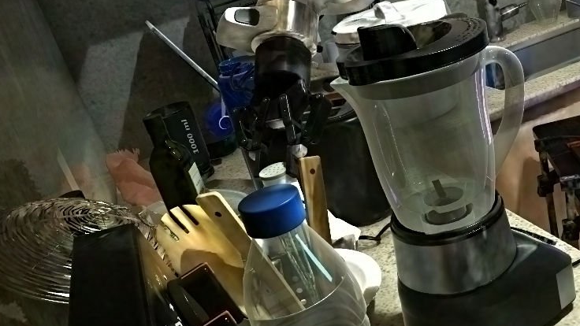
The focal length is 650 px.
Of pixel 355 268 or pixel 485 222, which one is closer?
pixel 485 222

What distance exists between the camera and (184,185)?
1084mm

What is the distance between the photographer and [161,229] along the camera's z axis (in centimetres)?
60.7

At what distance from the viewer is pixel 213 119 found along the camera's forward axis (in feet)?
4.48

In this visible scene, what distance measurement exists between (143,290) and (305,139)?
1.514ft

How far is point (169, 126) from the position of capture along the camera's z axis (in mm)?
1506

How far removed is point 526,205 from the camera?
5.095 ft

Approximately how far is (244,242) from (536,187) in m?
1.15

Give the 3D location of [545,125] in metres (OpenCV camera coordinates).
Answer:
(0.583, -0.087, 1.432)

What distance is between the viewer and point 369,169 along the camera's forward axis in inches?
41.73

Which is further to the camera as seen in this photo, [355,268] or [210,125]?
[210,125]

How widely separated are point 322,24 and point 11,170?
4.341 feet

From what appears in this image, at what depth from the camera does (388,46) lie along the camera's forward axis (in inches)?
23.41

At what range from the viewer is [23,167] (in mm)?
788

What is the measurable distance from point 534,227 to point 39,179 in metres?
0.67

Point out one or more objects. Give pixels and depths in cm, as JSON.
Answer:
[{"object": "black lid", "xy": [426, 48], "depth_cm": 57.7}, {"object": "round rippled disc", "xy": [135, 219], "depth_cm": 60.7}, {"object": "wooden spatula", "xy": [314, 205], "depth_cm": 64.0}, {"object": "wooden utensil", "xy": [230, 225], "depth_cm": 59.4}, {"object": "blender jar", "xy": [421, 127], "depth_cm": 59.8}]

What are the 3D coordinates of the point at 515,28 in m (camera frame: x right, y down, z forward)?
(0.733, -0.438, 2.065)

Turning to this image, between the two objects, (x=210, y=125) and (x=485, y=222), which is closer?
(x=485, y=222)
